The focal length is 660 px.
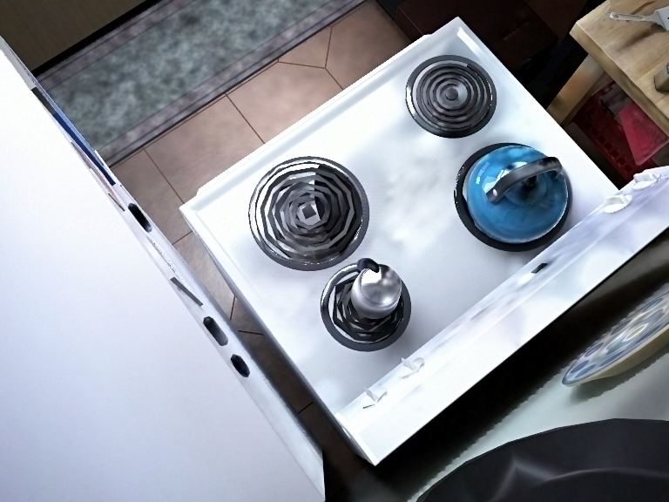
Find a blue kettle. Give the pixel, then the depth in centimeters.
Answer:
(500,224), 129.0 centimeters

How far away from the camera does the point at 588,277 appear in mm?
1109

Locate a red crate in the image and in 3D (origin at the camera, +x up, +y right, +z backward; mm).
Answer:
(588,108), at (436, 777, -2021)

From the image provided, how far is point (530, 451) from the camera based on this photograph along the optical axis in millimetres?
504

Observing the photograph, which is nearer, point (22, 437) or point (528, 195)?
point (22, 437)

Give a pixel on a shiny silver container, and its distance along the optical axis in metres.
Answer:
[369, 301], 1.199 metres

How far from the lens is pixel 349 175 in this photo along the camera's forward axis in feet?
4.613

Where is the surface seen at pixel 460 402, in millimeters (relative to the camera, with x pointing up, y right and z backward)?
(-422, 351, -1844)

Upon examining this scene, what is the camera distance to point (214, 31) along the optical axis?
2525 millimetres

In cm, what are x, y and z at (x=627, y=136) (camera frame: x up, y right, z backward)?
(27.3, 69.9, -157.6)

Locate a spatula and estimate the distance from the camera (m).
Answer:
[660,16], 1.519 m

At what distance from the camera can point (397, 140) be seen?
1.432 metres

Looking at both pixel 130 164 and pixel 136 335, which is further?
pixel 130 164

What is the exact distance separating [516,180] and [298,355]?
0.532 metres

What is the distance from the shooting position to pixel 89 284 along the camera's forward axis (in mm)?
594

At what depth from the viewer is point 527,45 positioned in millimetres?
2332

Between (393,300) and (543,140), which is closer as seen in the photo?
(393,300)

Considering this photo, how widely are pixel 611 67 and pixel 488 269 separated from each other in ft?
1.889

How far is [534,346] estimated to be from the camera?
5.855ft

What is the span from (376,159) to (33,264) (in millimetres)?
922

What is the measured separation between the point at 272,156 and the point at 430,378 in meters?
0.611
